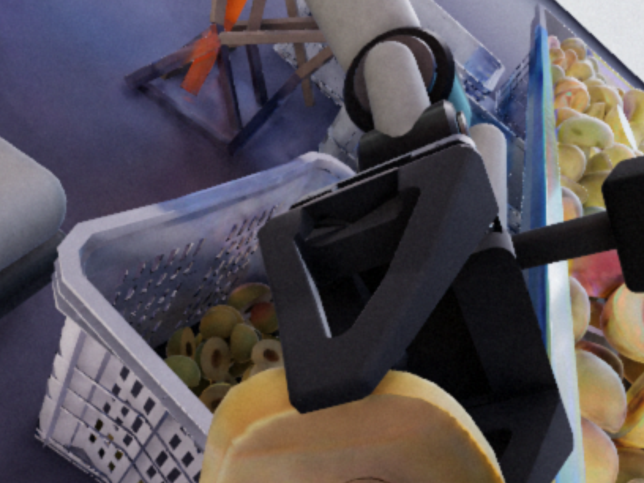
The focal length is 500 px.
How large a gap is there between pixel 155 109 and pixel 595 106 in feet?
2.46

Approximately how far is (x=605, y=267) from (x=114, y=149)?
754 mm

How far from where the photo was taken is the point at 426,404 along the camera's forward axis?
84 millimetres

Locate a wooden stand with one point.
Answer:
(223, 43)

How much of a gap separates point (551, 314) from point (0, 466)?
20.35 inches

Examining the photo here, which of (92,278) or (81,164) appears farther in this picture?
(81,164)

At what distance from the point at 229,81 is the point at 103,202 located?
1.194ft

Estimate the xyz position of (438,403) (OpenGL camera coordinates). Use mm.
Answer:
(21, -29, -85)

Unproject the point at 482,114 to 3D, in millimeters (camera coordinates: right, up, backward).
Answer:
(356, 276, -1113)

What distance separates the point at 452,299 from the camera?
0.564 feet

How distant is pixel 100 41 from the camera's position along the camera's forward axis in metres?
1.03

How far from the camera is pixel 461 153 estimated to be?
0.415 ft

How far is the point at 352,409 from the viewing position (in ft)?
0.28

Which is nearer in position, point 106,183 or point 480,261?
point 480,261

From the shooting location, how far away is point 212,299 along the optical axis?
67.2 centimetres

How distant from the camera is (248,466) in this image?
87mm

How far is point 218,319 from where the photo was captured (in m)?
0.60

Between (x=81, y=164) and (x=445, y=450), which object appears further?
(x=81, y=164)
